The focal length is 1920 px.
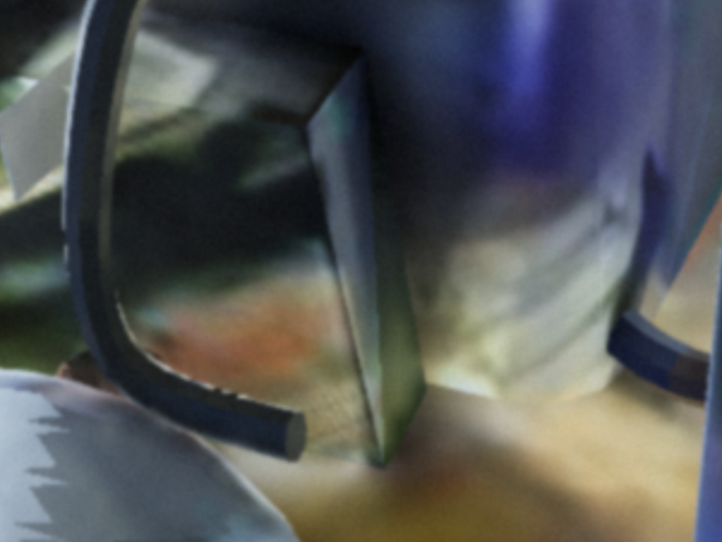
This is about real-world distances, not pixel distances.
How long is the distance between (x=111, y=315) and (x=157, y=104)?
5.7 cm

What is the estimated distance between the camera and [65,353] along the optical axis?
580mm

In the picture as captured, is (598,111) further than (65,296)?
No

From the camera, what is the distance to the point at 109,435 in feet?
1.683

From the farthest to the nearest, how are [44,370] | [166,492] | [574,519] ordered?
[44,370], [574,519], [166,492]

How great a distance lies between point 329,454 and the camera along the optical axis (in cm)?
56.1

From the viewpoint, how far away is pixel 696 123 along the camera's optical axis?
1.923 ft

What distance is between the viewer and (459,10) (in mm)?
467

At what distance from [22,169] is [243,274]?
6.5cm

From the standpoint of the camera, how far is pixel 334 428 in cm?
55.1

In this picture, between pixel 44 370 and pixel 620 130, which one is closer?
pixel 620 130

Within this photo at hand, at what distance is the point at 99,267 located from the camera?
0.483 metres

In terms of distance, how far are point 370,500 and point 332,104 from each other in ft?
0.421

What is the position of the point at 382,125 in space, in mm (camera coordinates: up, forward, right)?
(38, 508, 6)

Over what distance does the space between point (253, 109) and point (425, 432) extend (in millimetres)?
135

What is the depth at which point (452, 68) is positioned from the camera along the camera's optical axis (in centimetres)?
48.2

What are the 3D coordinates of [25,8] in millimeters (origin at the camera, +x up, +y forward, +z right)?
(71, 521, -90)
